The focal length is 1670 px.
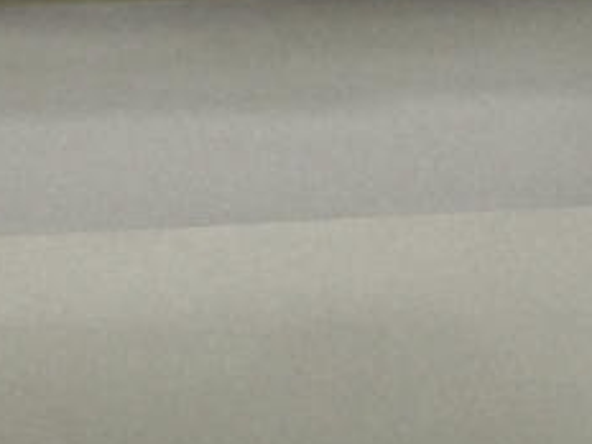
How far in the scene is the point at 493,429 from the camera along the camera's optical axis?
7.1 centimetres

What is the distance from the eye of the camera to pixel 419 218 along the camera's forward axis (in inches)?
2.81

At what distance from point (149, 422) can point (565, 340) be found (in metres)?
0.018

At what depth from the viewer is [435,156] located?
7.28 inches

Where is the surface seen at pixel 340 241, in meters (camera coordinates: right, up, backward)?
(0.002, -0.001, -0.071)

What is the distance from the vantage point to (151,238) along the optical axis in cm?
7.1

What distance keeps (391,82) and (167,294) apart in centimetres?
11.7

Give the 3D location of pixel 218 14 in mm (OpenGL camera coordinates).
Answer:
(-9, 23, -186)

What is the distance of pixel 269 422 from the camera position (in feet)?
0.232

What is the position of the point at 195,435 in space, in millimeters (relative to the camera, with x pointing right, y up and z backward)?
(-4, -9, -71)

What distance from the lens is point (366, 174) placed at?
185mm

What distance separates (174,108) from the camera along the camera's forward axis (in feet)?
0.606

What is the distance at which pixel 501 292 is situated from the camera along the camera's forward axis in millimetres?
71

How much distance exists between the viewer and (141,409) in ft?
0.232
